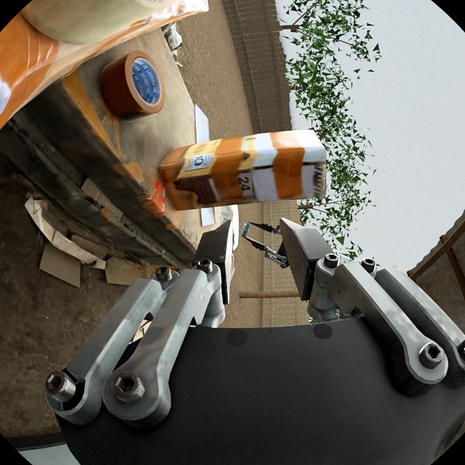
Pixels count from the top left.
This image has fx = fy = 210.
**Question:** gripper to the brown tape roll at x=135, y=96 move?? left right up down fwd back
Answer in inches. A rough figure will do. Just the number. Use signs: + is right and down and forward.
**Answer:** (-6, -5, +5)

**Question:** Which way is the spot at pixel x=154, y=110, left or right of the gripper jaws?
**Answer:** left

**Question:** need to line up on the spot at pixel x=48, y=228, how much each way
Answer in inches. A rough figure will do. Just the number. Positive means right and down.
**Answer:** (-15, +3)

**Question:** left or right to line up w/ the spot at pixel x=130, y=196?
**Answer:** left

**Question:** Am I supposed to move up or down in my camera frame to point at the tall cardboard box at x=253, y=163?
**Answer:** up

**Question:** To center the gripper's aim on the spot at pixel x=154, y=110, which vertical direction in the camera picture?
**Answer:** up

